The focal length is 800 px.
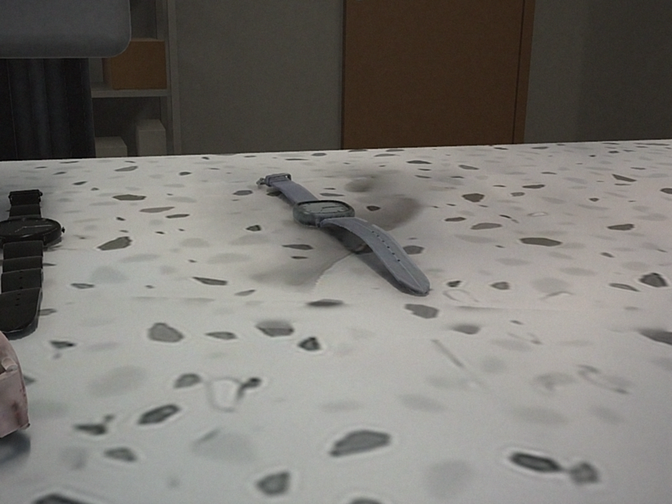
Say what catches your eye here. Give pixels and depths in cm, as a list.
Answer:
- black wristwatch [27, 239]: 38.5 cm
- grey wristwatch [376, 238]: 37.0 cm

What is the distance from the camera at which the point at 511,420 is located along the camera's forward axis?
0.767ft

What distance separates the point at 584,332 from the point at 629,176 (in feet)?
1.051

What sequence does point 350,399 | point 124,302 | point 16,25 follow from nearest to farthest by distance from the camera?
1. point 350,399
2. point 124,302
3. point 16,25

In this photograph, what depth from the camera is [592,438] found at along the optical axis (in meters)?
0.225

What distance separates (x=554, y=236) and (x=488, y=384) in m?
0.189

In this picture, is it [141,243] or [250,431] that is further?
[141,243]

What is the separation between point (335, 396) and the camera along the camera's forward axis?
0.810 ft

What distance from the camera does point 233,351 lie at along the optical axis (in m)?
0.278

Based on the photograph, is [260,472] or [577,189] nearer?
[260,472]

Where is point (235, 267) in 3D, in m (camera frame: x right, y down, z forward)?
(-0.046, 0.007, 0.367)

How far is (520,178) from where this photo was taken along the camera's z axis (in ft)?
1.871

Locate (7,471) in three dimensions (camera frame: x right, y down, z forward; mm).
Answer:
(-84, 56, 205)

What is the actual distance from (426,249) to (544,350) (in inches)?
4.91

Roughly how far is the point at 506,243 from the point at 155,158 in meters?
0.318

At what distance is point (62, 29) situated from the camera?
67.3 cm

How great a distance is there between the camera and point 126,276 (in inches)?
13.86

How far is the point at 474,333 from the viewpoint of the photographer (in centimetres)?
29.7
